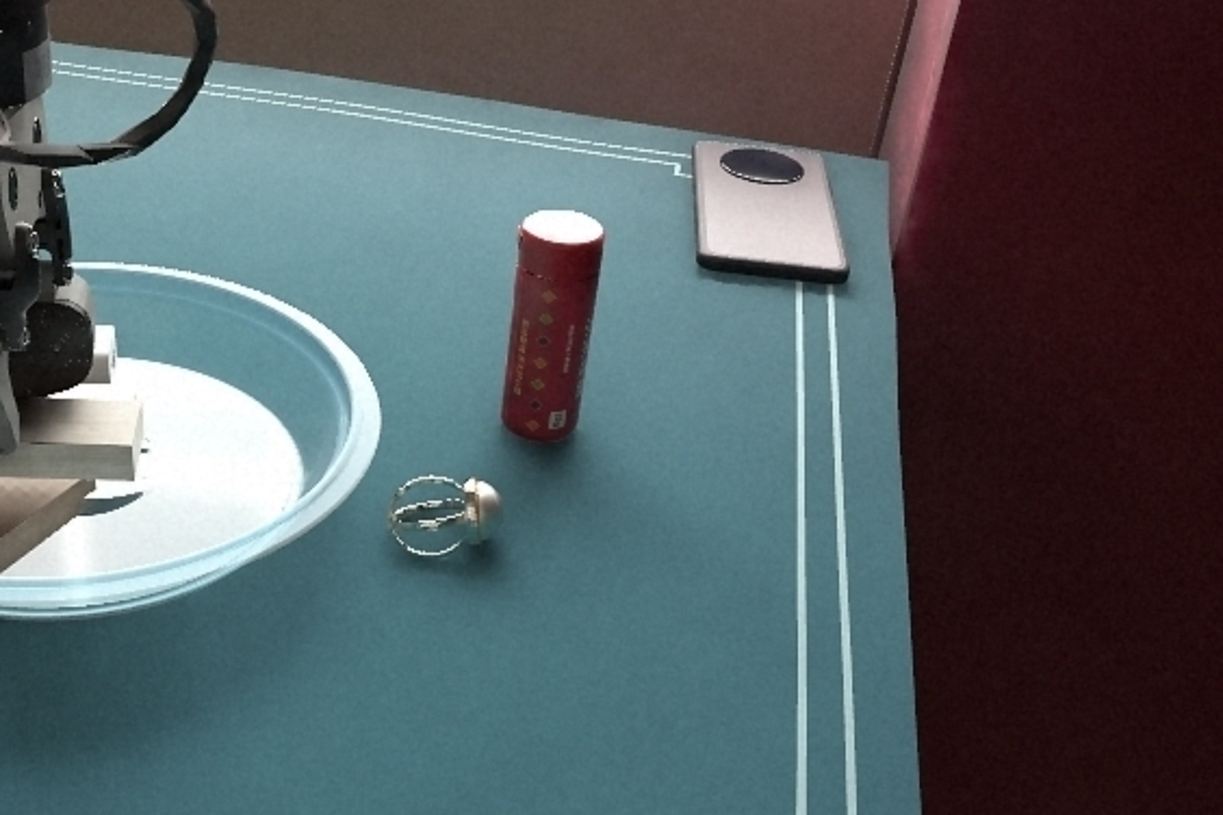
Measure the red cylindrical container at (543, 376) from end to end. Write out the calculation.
Physical size ~ 9.4 cm
Edge pixels: (533, 442), (564, 210)
Size in pixels = sqrt((564 - 533)**2 + (442 - 210)**2) = 234 px
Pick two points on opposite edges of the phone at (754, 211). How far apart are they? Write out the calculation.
Physical size ~ 7.8 cm
Edge pixels: (694, 204), (839, 221)
Size in pixels = sqrt((839 - 694)**2 + (221 - 204)**2) = 146 px
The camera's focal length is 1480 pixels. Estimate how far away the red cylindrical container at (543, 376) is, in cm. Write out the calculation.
Distance from the camera = focal length * physical size / size in pixels = 1480 * 9.4 / 234 = 59.5 cm
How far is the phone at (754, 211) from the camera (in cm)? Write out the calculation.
Distance from the camera = focal length * physical size / size in pixels = 1480 * 7.8 / 146 = 79.1 cm
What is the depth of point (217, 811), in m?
0.443
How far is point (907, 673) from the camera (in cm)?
52.0
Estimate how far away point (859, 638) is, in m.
0.532
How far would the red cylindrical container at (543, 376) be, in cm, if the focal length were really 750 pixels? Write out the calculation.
Distance from the camera = focal length * physical size / size in pixels = 750 * 9.4 / 234 = 30.1 cm
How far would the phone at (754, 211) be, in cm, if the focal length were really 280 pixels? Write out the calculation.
Distance from the camera = focal length * physical size / size in pixels = 280 * 7.8 / 146 = 15.0 cm
